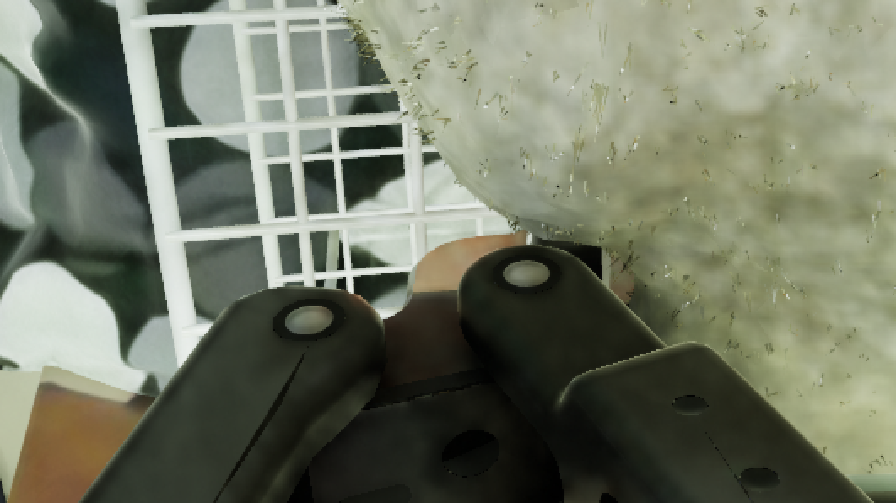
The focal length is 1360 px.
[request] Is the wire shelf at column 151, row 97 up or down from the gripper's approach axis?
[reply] down
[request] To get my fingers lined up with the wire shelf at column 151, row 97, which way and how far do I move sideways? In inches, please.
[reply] left by 4.8 in
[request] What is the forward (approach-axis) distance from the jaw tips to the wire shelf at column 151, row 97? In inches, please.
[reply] 4.9 in
